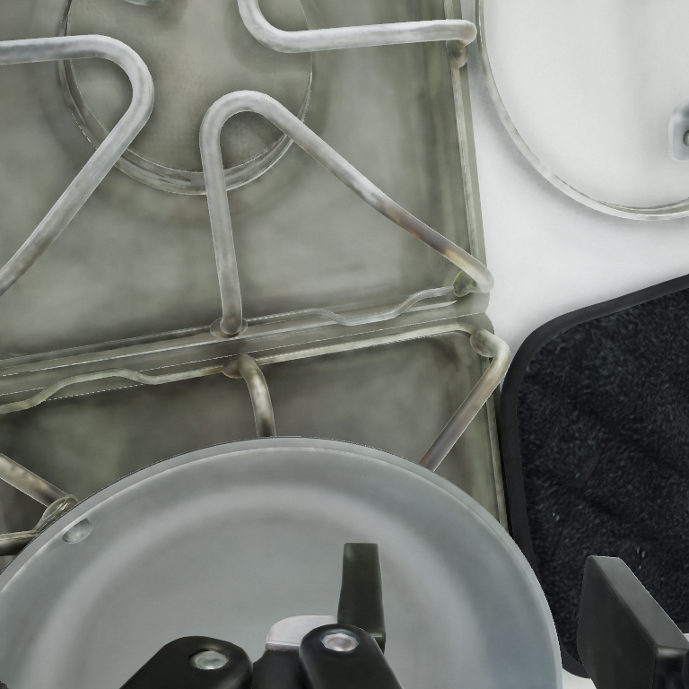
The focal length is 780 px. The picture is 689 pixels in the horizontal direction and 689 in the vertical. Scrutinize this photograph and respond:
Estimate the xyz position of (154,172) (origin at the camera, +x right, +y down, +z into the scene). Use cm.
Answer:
(-7.4, -6.7, 30.4)

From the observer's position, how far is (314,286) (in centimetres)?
33.9

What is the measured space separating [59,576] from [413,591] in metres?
0.130

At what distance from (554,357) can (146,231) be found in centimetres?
17.8

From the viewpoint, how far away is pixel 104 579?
0.885 feet

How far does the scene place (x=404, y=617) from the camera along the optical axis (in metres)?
0.303

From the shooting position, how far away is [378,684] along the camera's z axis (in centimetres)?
10.5

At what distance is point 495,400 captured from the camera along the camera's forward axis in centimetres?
34.4

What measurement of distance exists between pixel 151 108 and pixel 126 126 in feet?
0.034

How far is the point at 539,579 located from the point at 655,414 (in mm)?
91

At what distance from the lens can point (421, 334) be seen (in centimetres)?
32.8

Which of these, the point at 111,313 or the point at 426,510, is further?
the point at 111,313

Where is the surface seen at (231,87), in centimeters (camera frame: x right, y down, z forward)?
(-4.1, -9.5, 28.6)

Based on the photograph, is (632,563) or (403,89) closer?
(403,89)

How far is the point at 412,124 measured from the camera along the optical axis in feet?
1.119

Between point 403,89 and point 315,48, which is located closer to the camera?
point 315,48

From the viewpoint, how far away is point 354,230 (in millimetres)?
340
